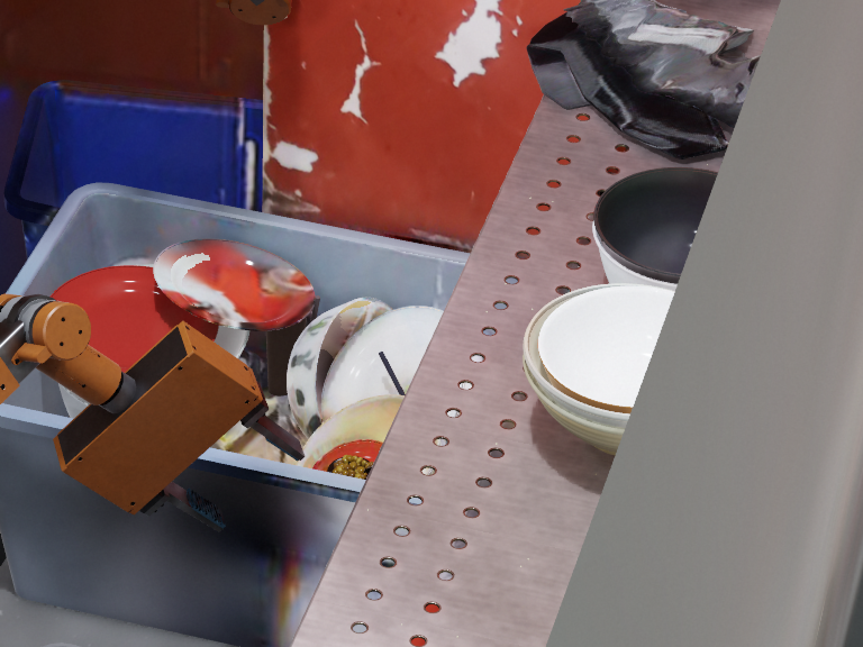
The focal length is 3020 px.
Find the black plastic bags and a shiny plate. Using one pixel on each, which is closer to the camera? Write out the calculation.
Black plastic bags: at (671, 85), depth ≈ 270.7 cm
Shiny plate: at (235, 269), depth ≈ 332.1 cm
Depths: 270.7 < 332.1
Answer: black plastic bags
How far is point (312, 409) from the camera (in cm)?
321.9
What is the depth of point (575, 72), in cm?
273.1
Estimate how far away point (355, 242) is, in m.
3.307
